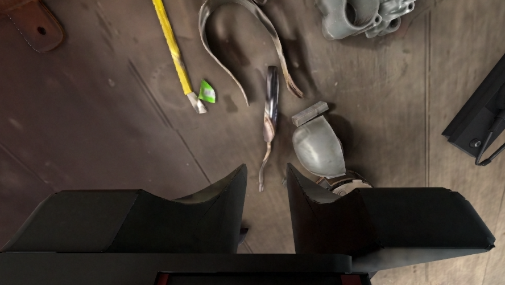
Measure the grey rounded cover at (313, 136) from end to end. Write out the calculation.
True span ~ 10.8 cm
Opposite edges: (304, 110), (329, 178)
Span in the image = sqrt((329 - 304)**2 + (178 - 110)**2) = 72 px
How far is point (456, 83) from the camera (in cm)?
28.0
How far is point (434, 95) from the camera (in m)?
0.282
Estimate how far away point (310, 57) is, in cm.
23.4
